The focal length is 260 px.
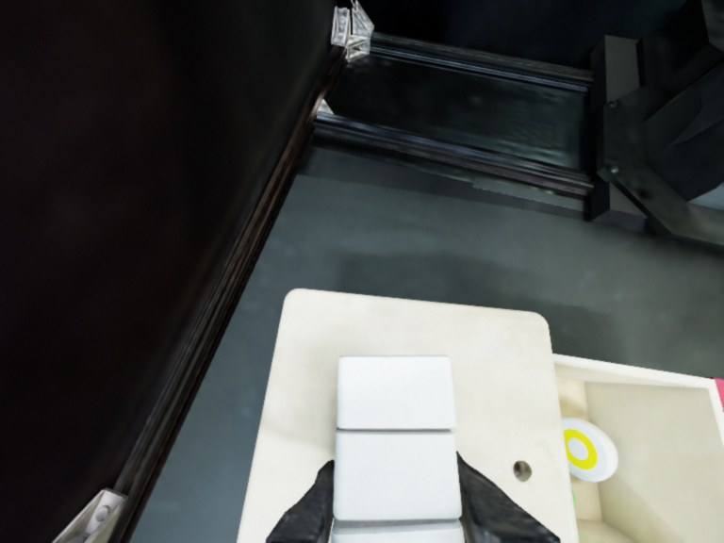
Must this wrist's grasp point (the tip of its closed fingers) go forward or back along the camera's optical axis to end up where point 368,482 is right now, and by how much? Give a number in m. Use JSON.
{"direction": "back", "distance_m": 0.019}

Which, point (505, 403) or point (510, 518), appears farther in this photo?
point (505, 403)

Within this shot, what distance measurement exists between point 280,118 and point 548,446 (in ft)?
1.171

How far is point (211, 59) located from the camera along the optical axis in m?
0.189

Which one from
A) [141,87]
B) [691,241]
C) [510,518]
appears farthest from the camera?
[691,241]

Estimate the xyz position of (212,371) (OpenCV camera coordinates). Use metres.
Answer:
(-0.138, 0.093, 0.242)

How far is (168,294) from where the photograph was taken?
0.207 m

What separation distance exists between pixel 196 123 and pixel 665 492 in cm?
39.3

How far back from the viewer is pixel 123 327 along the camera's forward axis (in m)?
0.178

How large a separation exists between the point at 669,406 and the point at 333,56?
0.484 m

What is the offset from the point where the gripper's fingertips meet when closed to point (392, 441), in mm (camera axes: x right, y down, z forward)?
(-1, -19, -16)

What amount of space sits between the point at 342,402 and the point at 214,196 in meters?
0.218

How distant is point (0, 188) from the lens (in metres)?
0.108

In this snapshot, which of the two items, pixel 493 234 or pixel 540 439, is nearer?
pixel 540 439

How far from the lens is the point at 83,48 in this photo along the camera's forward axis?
12.1cm

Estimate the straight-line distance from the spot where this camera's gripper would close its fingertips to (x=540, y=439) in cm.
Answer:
8.4

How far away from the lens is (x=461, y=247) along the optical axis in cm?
28.2

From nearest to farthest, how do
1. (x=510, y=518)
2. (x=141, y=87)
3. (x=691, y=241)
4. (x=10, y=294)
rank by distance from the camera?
(x=510, y=518)
(x=10, y=294)
(x=141, y=87)
(x=691, y=241)

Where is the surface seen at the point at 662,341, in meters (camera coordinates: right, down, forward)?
(0.284, 0.066, 0.248)

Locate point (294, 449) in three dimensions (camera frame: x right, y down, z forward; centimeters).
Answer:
(-3.3, 8.6, 12.6)

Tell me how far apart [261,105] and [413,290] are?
23.7 cm

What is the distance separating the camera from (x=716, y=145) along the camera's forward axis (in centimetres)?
21.8

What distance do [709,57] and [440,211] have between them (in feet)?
0.961

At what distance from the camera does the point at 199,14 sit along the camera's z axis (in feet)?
0.560

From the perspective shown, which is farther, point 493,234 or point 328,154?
point 328,154

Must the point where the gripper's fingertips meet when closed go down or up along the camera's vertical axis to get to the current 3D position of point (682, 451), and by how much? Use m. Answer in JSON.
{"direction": "down", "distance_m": 0.037}

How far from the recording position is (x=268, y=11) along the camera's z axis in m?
0.231
